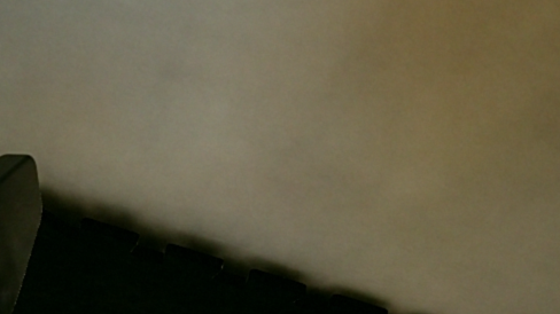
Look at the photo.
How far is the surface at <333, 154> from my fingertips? Approx. 234 millimetres.
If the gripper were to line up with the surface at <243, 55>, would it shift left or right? Left.
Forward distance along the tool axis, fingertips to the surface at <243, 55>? Approx. 183 millimetres.
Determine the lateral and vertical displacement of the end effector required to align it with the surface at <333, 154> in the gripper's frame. 21 millimetres right, then 98 millimetres down.
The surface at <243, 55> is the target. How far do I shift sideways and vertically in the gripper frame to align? 19 millimetres left, then 42 millimetres down.
